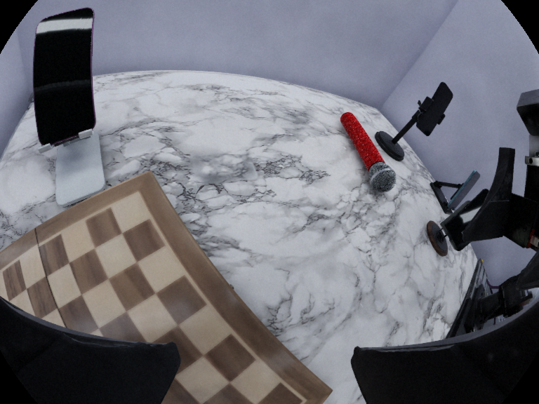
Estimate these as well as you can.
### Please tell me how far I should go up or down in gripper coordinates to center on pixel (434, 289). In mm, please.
133 down

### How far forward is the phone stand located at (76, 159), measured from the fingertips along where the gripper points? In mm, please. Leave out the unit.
123

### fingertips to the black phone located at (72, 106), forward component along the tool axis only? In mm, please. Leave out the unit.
78

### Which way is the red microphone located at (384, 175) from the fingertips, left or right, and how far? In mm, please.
211 right

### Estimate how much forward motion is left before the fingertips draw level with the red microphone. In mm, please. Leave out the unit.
280

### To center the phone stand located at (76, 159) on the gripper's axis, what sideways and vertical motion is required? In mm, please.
238 left / 99 up

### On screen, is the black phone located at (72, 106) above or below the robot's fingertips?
above

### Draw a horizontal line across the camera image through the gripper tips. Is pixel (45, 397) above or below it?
below

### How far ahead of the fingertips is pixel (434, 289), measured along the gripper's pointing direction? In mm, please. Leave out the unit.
209

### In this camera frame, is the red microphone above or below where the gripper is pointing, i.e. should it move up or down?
up

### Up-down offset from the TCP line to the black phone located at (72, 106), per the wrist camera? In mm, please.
148 up

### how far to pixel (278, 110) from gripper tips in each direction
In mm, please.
23 right / 208 up / 368 forward

